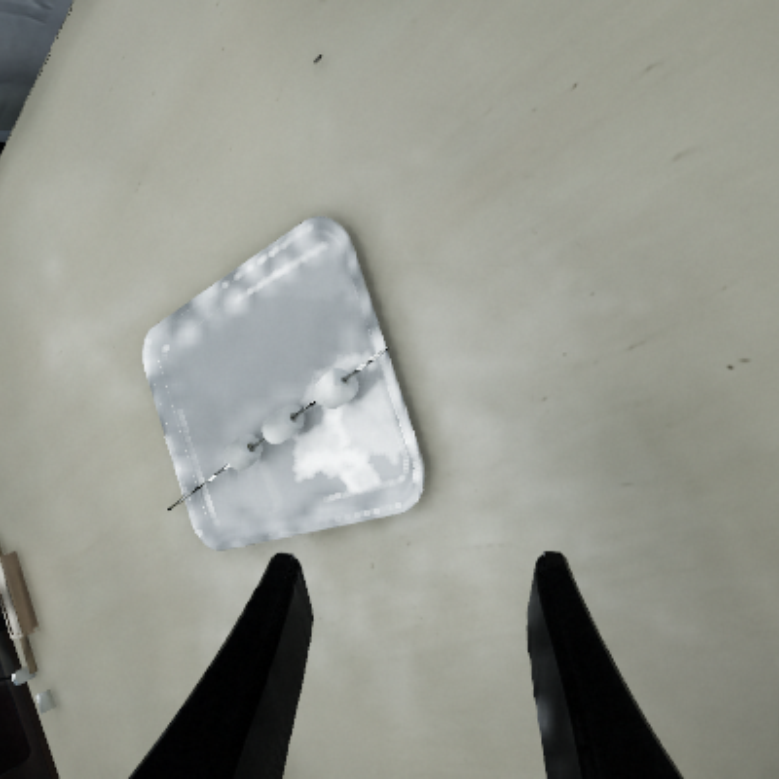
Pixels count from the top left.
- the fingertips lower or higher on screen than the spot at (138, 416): lower
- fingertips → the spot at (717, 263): 20 centimeters
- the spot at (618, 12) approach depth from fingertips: 24 centimeters
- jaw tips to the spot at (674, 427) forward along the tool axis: 13 centimeters
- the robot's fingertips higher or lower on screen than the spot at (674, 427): lower
